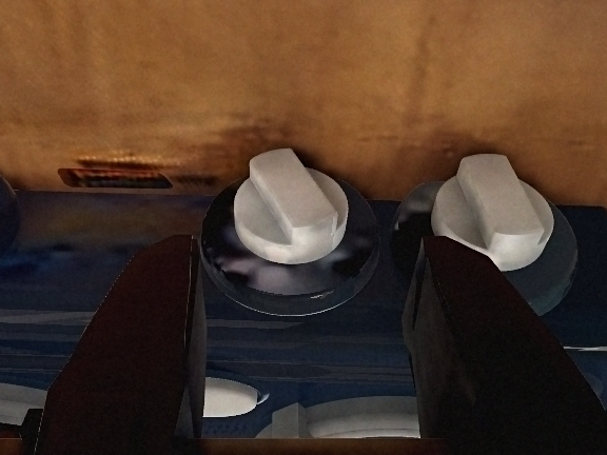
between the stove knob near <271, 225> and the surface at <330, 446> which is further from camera stove knob near <271, 225>
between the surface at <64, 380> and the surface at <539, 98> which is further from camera surface at <539, 98>
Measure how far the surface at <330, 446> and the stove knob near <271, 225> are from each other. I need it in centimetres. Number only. 6.5
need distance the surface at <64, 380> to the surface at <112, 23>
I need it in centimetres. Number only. 8.1
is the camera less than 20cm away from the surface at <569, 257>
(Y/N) Y.
